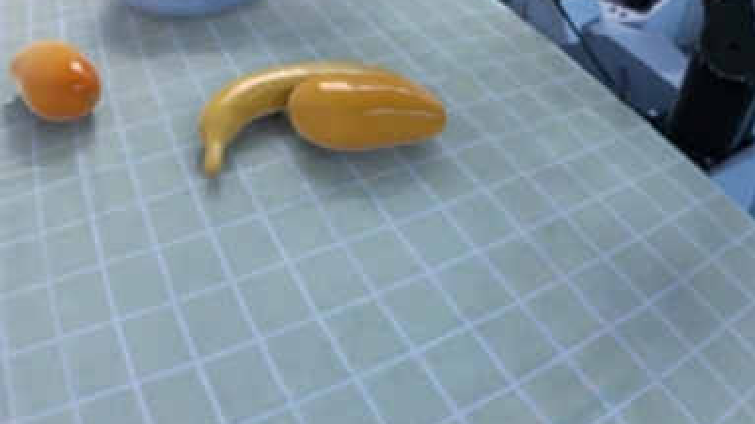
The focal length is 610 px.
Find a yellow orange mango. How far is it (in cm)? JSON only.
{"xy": [334, 115], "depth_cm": 43.7}
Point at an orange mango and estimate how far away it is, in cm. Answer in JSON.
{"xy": [75, 83], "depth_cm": 43.3}
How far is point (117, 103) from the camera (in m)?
0.491
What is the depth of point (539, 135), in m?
0.517
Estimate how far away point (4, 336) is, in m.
0.305
